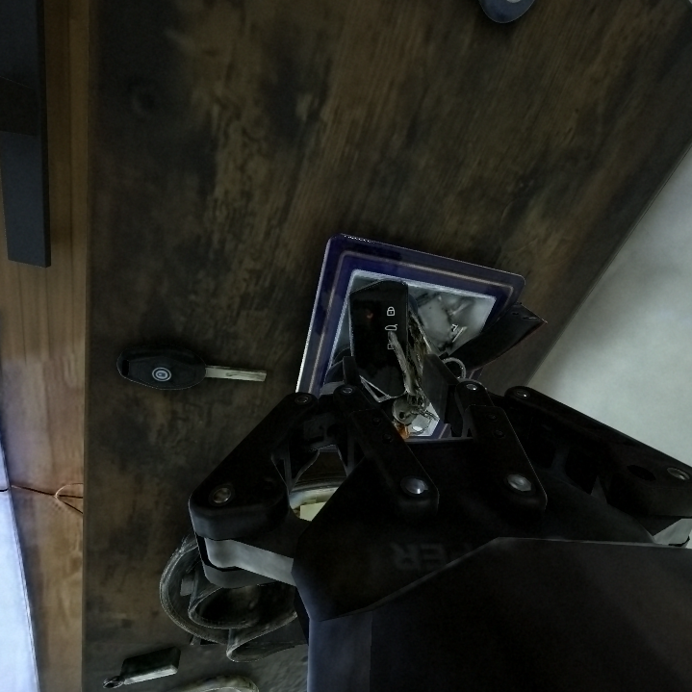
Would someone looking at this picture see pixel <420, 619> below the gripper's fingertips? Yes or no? Yes.
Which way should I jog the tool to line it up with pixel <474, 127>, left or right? Right.
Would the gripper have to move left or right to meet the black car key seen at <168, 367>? For the black car key seen at <168, 367>, it's left.
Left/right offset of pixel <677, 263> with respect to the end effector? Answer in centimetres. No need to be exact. I'd say 22 centimetres to the right.
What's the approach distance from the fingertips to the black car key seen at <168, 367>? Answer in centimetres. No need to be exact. 2 centimetres in the pointing direction.
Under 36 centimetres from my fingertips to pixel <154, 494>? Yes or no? yes
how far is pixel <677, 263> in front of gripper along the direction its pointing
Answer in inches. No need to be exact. That'd be 2 inches.
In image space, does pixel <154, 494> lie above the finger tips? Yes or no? No.
